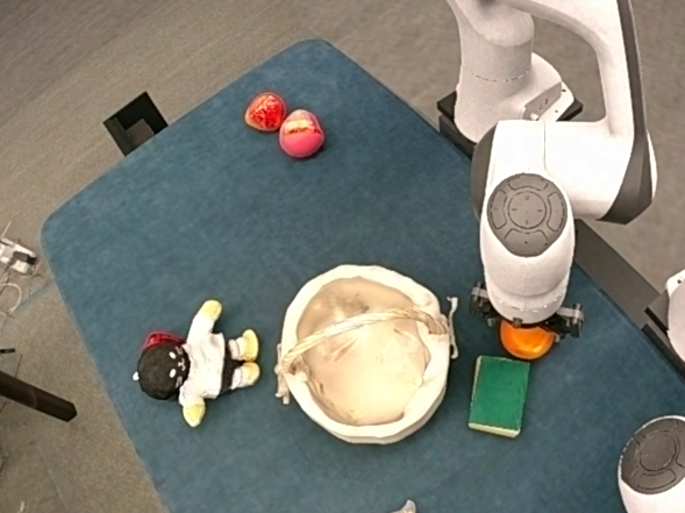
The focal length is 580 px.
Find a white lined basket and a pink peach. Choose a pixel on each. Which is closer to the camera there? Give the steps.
White lined basket: at (386, 387), depth ≈ 77.5 cm
Pink peach: at (295, 130), depth ≈ 93.2 cm
Depths: 77.5 < 93.2
Closer: white lined basket
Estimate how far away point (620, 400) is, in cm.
71.7
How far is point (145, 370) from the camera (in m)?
0.795
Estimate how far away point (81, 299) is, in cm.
97.9
